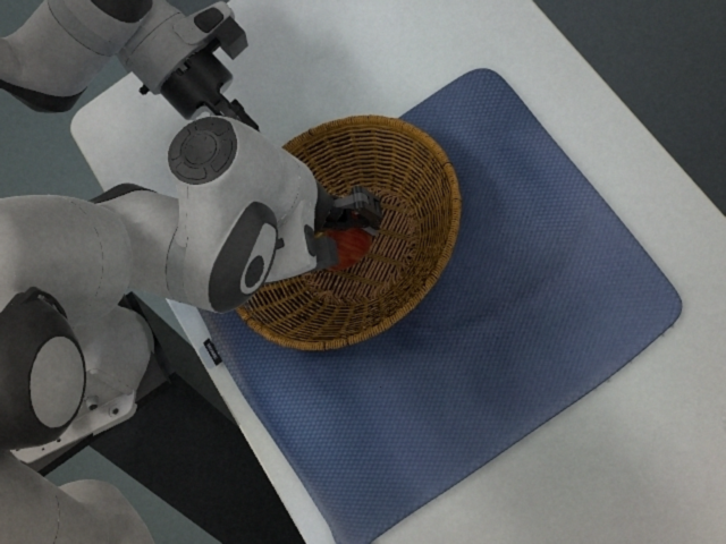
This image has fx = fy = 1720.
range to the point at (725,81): 2.77m.
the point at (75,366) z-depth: 1.27m.
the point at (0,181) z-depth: 3.28m.
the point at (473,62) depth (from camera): 1.99m.
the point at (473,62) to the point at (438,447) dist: 0.48m.
